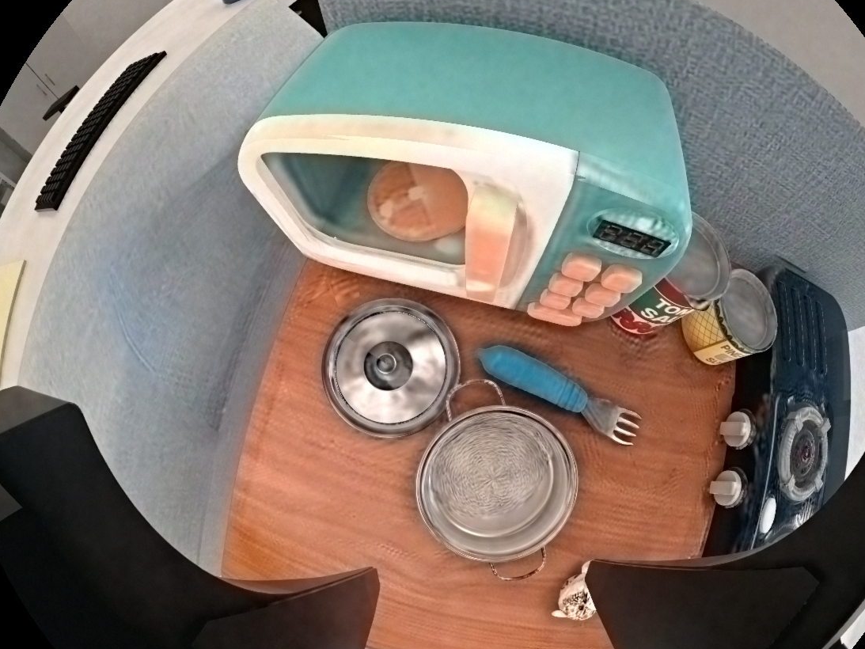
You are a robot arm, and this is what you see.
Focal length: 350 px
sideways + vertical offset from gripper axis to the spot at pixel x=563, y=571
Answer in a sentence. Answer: In the gripper's frame, pointing the fingers straight at the spot at pixel x=563, y=571 calls for a shift of 6.9 cm to the right and 10.5 cm down.
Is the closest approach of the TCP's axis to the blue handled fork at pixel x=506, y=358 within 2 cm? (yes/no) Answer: No
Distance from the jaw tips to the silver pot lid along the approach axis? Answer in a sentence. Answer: Only counting the approach direction, the silver pot lid is forward of the fingertip plane by 15.1 cm.
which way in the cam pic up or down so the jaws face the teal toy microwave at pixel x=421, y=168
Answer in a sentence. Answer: For pointing at the teal toy microwave, the required shift in the wrist image is up.
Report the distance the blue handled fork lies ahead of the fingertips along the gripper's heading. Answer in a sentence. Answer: To be level with the blue handled fork, the gripper must still advance 13.6 cm.
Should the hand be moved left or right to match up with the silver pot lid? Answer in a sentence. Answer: To bring the tool in line with the silver pot lid, nudge it left.
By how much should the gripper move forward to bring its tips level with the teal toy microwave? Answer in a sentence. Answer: Projected onto the approach axis, the distance from the fingertips to the teal toy microwave comes to 5.9 cm.
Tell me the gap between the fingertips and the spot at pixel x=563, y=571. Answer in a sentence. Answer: The gap from the gripper tips to the spot at pixel x=563, y=571 is around 15.2 cm.
